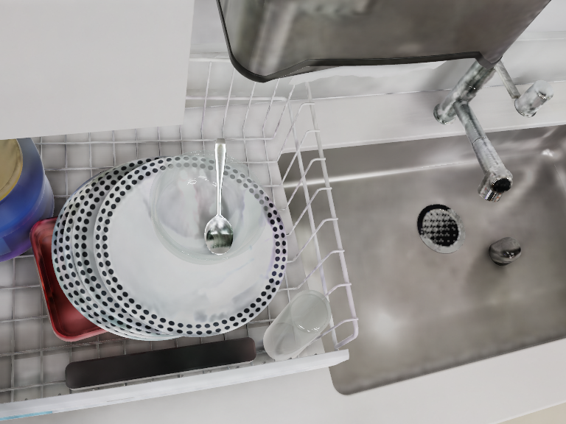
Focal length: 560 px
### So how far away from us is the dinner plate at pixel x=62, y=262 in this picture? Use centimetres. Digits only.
73.4

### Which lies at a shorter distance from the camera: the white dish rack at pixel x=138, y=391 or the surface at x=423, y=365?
white dish rack at pixel x=138, y=391

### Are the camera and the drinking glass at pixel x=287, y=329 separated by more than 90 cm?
No.

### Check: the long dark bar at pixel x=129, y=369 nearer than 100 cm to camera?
Yes.

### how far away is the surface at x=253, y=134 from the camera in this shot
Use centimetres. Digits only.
97.1

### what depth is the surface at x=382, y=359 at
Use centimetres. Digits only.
100.9

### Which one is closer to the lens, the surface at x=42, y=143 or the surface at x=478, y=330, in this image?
surface at x=42, y=143

